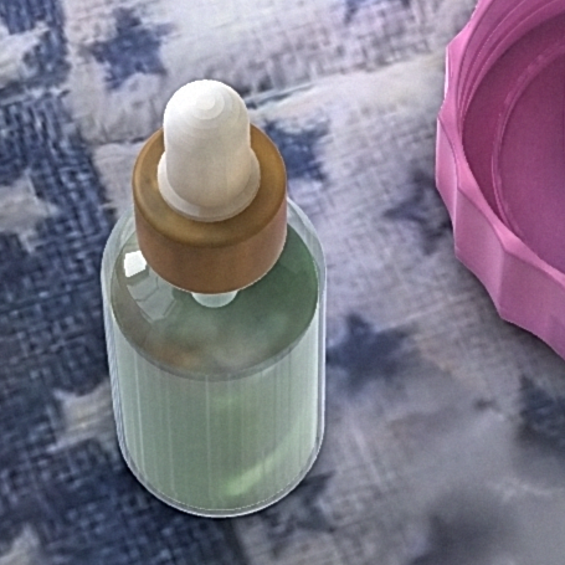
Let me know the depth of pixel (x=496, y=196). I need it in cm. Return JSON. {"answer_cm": 52.7}
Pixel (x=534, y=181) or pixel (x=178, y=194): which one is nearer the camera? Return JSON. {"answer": "pixel (x=178, y=194)"}
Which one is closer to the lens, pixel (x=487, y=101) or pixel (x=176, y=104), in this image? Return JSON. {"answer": "pixel (x=176, y=104)"}
